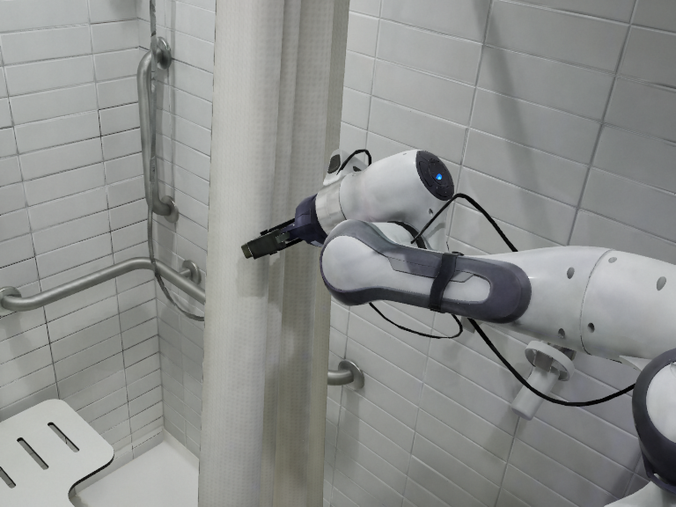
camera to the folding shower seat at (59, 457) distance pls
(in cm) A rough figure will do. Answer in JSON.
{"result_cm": 184}
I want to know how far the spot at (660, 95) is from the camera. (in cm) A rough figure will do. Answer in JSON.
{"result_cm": 98}
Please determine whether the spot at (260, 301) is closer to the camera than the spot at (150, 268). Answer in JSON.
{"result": true}
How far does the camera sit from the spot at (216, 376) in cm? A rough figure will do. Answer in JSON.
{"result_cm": 120}
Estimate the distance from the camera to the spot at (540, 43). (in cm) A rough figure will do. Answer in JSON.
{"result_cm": 108}
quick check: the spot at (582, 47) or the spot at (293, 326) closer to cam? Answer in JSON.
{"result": "spot at (582, 47)"}
